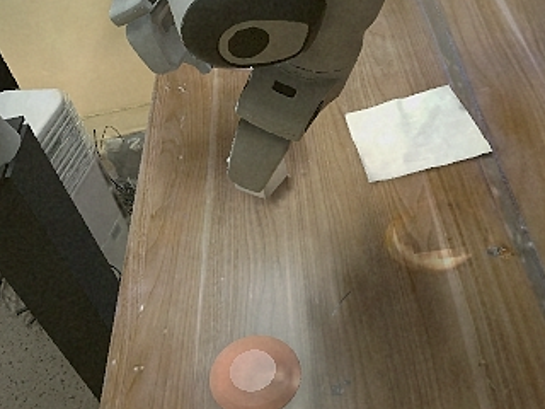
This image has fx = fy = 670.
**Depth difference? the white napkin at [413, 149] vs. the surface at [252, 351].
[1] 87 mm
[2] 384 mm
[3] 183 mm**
3

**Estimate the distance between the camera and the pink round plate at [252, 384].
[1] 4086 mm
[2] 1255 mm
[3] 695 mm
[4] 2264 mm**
3

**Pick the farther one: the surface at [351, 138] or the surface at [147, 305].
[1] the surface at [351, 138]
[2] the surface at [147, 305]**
1

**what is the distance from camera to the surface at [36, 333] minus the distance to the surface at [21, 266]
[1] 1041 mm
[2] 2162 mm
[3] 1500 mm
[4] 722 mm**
4

